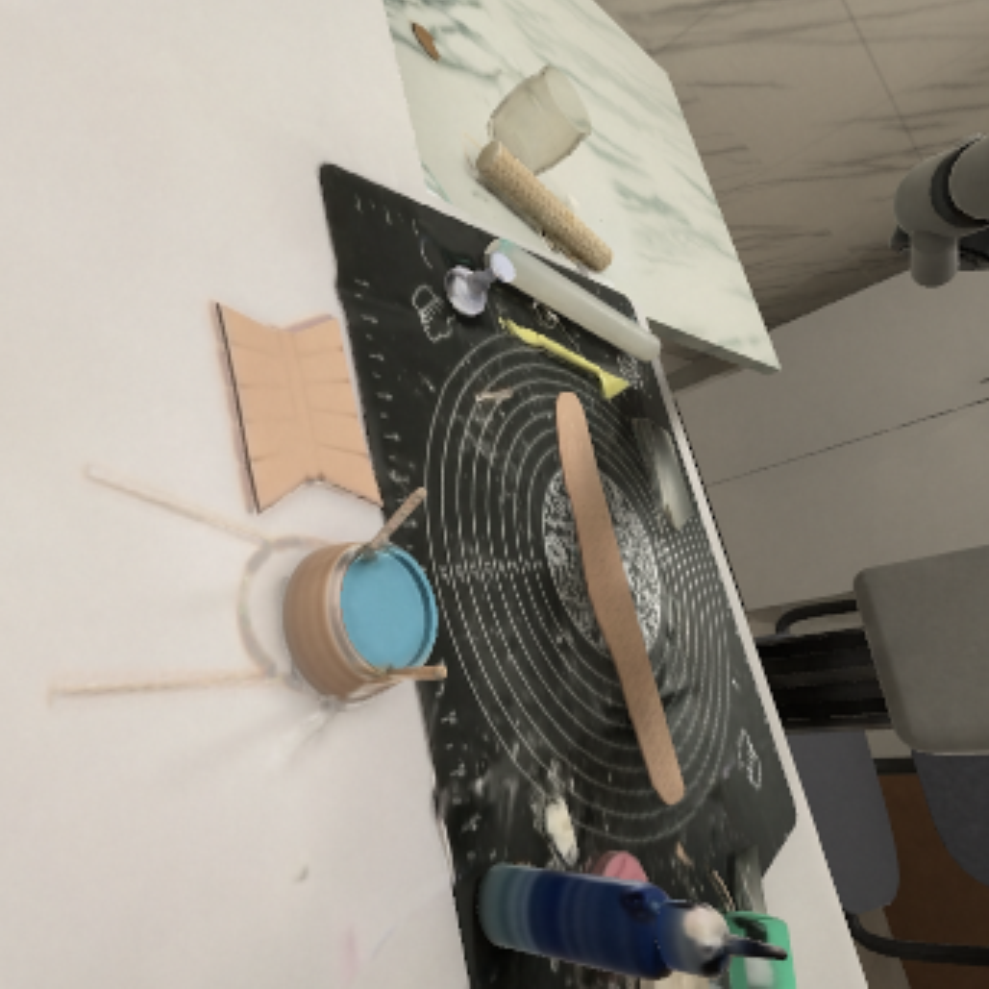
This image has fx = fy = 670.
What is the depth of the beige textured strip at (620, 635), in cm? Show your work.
Real span ≈ 28.6 cm
Edge pixels: (556, 395), (666, 804)
Span in the image = √((666 - 556)² + (804 - 395)²) = 424 px
Depth = focal length · real span / span in the image = 670 · 28.6 / 424 = 45.2 cm
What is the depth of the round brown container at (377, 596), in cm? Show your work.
Real span ≈ 6.9 cm
Edge pixels: (282, 607), (432, 590)
Span in the image = √((432 - 282)² + (607 - 590)²) = 151 px
Depth = focal length · real span / span in the image = 670 · 6.9 / 151 = 30.6 cm
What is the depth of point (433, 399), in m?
0.416
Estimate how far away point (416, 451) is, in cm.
38.9
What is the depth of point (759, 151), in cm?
155.3
